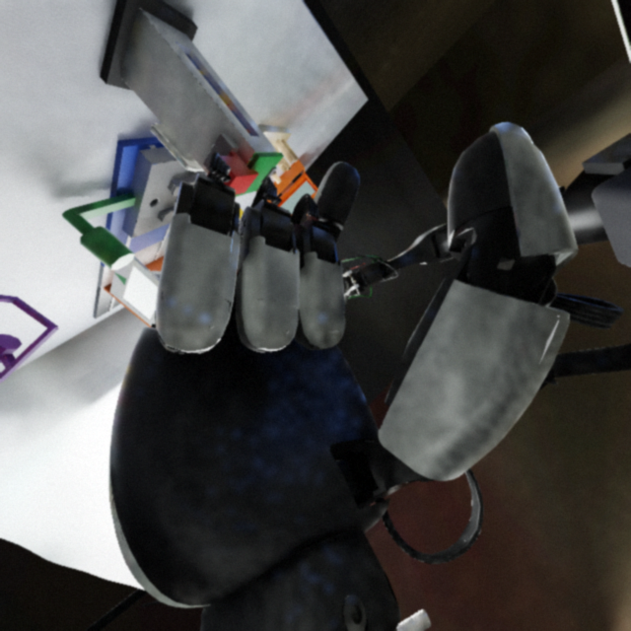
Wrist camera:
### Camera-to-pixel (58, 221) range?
21.3 centimeters

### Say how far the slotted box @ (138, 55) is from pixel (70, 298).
33.3 centimeters

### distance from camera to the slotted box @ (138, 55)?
14.1 centimeters

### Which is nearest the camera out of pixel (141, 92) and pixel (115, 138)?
pixel (141, 92)

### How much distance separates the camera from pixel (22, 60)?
11.8 centimeters

